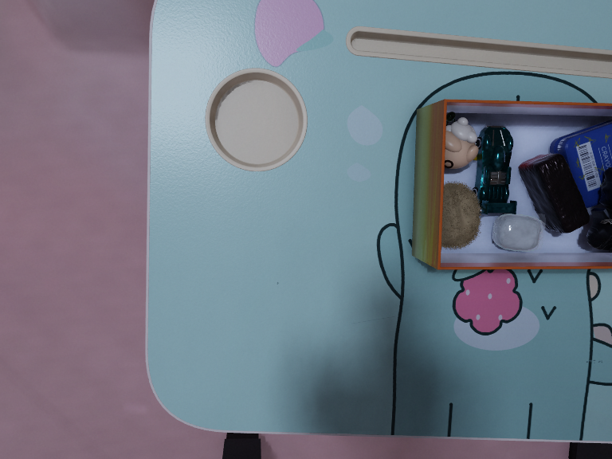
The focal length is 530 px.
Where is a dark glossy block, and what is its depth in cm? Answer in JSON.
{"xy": [562, 200], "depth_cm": 43.0}
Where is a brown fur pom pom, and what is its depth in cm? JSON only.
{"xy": [460, 221], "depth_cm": 41.7}
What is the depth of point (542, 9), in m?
0.453
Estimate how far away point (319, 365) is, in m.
0.470
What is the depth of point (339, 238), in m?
0.459
